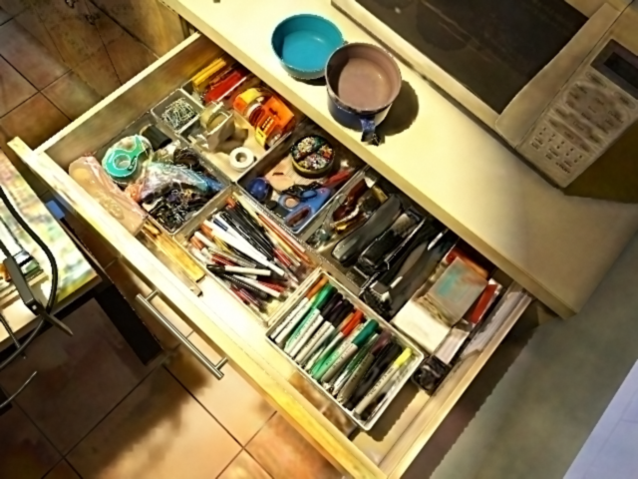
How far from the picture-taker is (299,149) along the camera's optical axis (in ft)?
3.26

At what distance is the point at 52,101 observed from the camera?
189.1cm

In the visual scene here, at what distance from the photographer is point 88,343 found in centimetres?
157.4

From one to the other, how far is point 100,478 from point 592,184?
143.6 cm

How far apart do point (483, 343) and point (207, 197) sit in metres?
0.55

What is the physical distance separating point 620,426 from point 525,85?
0.47m

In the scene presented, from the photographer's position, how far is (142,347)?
146.9cm

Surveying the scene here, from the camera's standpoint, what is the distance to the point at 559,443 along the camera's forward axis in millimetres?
475

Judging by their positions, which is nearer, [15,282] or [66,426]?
[15,282]

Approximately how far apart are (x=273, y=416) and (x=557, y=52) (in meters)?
1.25

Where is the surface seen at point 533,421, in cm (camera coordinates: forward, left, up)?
(57.0, -23.9, -20.2)

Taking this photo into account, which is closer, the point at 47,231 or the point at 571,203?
the point at 571,203

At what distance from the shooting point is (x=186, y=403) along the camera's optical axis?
5.012 feet

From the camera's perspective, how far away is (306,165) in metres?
0.98

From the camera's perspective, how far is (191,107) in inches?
39.88

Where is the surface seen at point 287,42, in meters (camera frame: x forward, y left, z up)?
(0.866, 0.053, 0.333)
